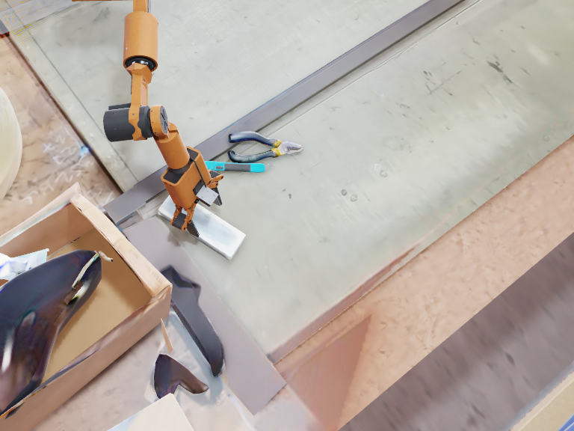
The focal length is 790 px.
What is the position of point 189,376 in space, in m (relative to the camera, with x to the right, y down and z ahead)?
(-0.192, 0.316, 1.554)

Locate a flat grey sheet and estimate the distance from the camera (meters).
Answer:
[243,377], 1.563 meters

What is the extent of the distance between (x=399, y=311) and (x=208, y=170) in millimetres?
520

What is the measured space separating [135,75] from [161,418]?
576mm

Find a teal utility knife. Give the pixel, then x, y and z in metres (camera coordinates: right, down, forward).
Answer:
(227, 167), at (-0.127, -0.101, 1.682)

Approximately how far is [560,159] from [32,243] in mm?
1208

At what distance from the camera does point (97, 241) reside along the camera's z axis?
5.297 ft

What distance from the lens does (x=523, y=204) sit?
5.942 feet

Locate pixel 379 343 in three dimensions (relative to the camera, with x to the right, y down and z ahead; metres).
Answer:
(0.193, 0.268, 1.647)

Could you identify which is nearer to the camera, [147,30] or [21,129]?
[147,30]

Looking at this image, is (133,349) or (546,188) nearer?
(133,349)

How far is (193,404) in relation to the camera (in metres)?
1.539

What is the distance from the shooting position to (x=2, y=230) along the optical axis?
1.598 m

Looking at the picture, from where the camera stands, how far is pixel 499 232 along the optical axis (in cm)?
177.8

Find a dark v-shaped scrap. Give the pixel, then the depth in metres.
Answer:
(176, 372), 1.550 metres

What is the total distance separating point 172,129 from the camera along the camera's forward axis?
1.352 meters

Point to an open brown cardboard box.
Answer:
[82,325]

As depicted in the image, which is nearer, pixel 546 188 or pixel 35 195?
pixel 35 195

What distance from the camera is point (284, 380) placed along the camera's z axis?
1.559m

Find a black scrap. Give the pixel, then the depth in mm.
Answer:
(179, 294), 1591 mm

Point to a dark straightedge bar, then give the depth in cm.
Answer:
(296,91), 177.0 cm

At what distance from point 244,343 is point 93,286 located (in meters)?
0.325

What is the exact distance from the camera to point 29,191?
1635mm
